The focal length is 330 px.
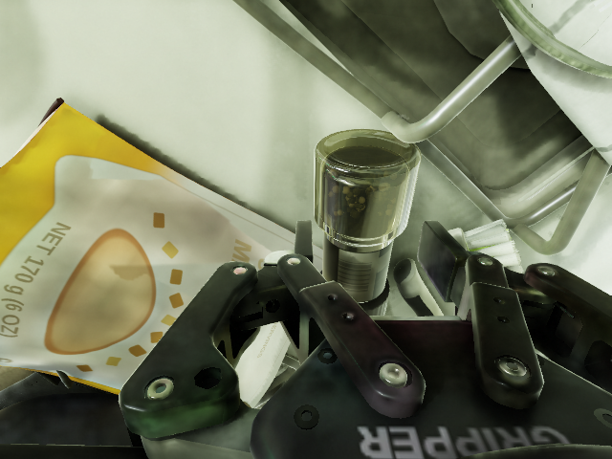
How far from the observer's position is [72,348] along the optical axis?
138mm

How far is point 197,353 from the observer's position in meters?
0.079

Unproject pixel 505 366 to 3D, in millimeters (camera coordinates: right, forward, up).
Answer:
(43, 71, -29)

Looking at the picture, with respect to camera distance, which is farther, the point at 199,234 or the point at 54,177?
the point at 199,234

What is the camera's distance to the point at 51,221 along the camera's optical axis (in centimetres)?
11.9

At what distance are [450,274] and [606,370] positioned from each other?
0.052m

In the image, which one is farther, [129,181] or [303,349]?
[129,181]

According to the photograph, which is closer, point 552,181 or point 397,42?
point 397,42

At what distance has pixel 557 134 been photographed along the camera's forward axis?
0.179 meters

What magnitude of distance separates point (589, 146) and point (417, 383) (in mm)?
176

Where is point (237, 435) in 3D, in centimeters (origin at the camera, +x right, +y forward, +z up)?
(-1.4, 7.0, -4.3)

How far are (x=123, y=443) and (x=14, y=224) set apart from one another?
0.113 m

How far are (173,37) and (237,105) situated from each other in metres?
0.035

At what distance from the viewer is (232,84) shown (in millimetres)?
145

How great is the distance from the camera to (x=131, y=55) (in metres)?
0.137

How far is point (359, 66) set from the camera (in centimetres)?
15.3

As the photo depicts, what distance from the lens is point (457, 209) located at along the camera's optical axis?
0.618 feet
